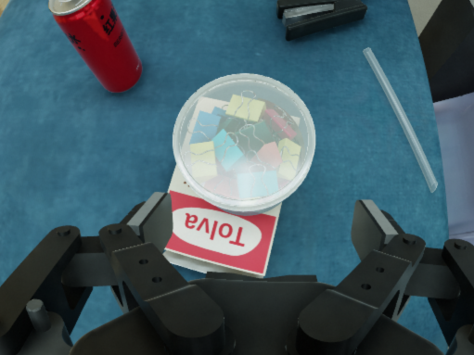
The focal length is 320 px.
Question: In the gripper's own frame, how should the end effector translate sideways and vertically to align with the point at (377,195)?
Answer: 4.7 in right, 2.4 in down.

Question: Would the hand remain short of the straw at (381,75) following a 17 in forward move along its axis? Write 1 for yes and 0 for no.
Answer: 0

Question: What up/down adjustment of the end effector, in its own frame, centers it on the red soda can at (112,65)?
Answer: 3.1 in up.

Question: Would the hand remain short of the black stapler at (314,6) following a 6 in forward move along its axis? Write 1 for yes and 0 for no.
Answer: 1

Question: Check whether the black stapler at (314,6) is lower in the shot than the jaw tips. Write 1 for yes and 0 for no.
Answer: 0.

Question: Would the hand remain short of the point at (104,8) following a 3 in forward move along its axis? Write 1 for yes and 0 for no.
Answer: 1

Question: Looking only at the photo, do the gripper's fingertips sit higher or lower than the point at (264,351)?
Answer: Higher.

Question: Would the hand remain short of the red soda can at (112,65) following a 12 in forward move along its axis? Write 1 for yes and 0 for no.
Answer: 0

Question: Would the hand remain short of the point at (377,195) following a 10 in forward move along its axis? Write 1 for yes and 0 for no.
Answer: 0

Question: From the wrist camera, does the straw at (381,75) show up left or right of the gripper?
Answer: Right.

